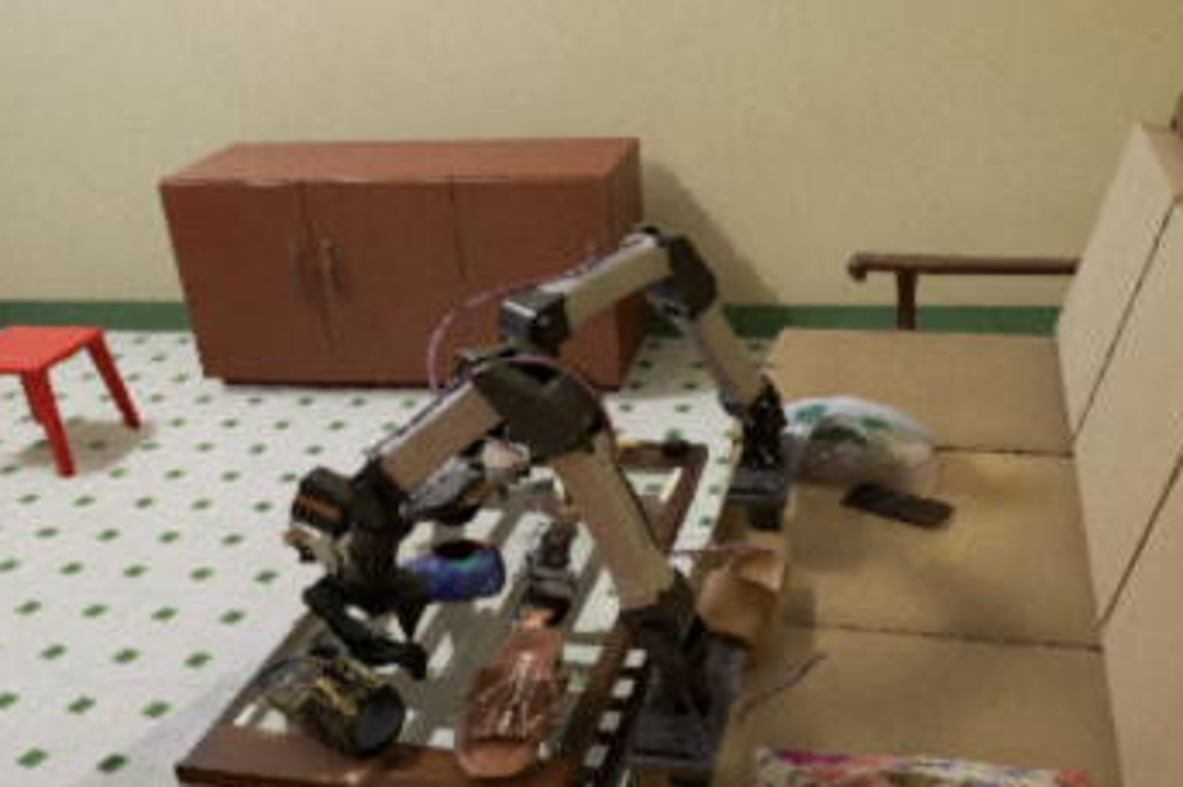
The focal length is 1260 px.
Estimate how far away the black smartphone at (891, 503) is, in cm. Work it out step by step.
Actual size: about 17.1 cm
Opposite edges: (850, 492), (945, 518)
Apparent size = sqrt((945 - 850)^2 + (518 - 492)^2) = 98 px
Distance = focal length * actual size / apparent size = 1260 * 17.1 / 98 = 219.9 cm
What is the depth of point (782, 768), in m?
1.454
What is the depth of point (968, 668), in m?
1.690
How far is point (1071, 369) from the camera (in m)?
2.425
